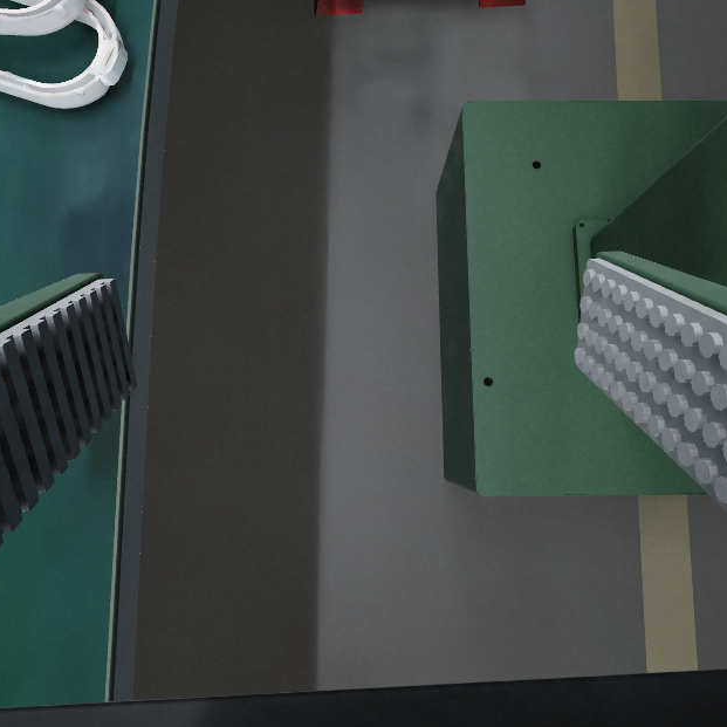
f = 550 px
Question: Straight-line distance, the point at x=699, y=454 to the point at x=519, y=278 (inches)?
Answer: 27.4 in.

Question: i need the depth for the point at x=519, y=278
Measure in inches.
Answer: 29.0 in.

Question: Less than 4.7 in between the lens and the point at x=46, y=584? (yes/no)
Answer: No.

Question: how far away is the point at x=611, y=390 from the camera in this shot
Measure in inches.
Answer: 3.7 in.

Question: Can you see whether the point at x=548, y=301 or the point at x=598, y=282 is farther from the camera?
Answer: The point at x=548, y=301.

